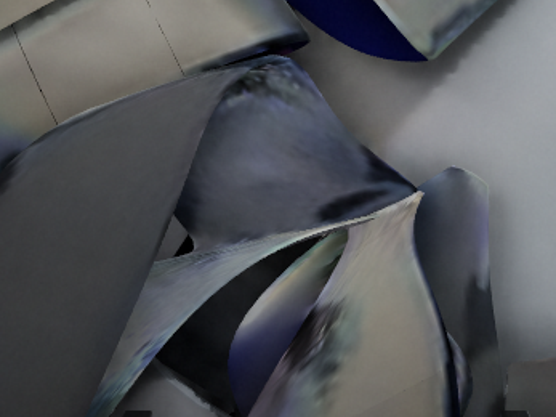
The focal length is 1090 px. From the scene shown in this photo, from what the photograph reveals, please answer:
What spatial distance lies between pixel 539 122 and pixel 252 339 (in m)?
0.073

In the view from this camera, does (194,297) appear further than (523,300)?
No

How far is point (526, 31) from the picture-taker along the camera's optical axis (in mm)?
216

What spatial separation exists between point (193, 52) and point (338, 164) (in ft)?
0.112

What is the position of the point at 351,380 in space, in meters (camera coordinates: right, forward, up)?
(0.012, 0.184, -0.029)

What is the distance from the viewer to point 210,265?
19.6 centimetres

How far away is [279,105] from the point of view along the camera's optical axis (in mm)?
205

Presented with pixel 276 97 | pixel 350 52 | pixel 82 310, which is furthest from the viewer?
pixel 350 52

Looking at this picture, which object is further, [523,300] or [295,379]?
[523,300]

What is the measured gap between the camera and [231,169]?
212mm

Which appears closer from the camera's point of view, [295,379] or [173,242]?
[295,379]

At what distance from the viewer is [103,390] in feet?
0.648

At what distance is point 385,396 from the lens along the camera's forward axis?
0.184 m

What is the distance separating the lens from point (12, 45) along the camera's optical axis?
203mm

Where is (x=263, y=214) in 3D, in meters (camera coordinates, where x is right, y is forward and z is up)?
(-0.003, 0.210, -0.001)

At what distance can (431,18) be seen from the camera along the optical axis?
0.199m

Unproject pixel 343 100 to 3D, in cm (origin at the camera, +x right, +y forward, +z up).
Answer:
(1.4, 22.6, 2.2)

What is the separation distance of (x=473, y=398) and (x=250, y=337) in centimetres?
4.5

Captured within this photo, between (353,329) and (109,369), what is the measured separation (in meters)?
0.046

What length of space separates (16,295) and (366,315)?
59 millimetres

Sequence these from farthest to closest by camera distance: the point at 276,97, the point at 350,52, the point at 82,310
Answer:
the point at 350,52, the point at 276,97, the point at 82,310

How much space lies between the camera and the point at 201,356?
237mm
